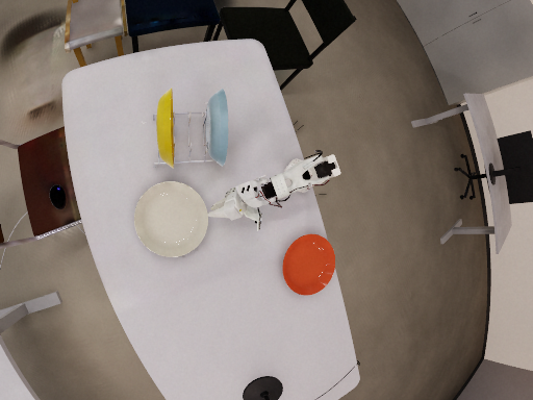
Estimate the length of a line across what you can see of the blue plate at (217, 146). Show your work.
True span ≈ 17.2 cm
Edge pixels: (216, 91), (216, 162)
Span in the image = 162 - 91 = 71 px
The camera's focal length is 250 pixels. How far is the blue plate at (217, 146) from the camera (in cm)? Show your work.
Distance from the camera = focal length * true span / span in the image = 250 * 17.2 / 71 = 60.6 cm
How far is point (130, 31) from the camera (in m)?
0.887
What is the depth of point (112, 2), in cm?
83.7
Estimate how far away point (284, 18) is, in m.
1.207
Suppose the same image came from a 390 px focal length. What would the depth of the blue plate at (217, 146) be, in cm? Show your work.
Distance from the camera = focal length * true span / span in the image = 390 * 17.2 / 71 = 94.5 cm
